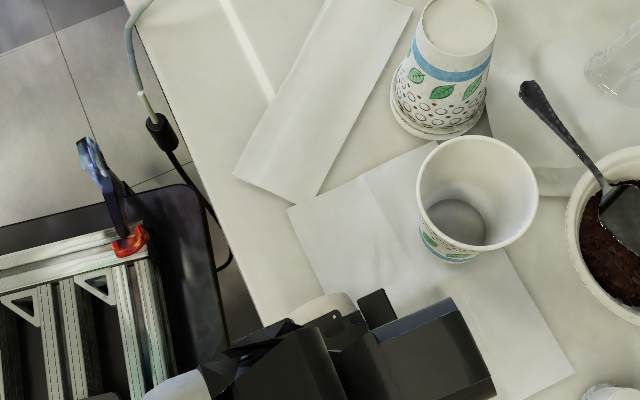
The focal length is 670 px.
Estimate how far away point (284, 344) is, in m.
0.282
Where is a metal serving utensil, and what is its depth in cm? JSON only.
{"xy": [625, 208], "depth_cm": 56.0}
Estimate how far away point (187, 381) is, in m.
0.263
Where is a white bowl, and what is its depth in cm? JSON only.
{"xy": [573, 207], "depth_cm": 54.2}
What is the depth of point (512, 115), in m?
0.609
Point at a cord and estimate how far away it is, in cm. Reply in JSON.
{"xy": [130, 57], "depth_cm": 70.9}
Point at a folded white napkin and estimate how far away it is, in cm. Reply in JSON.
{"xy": [299, 136], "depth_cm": 62.1}
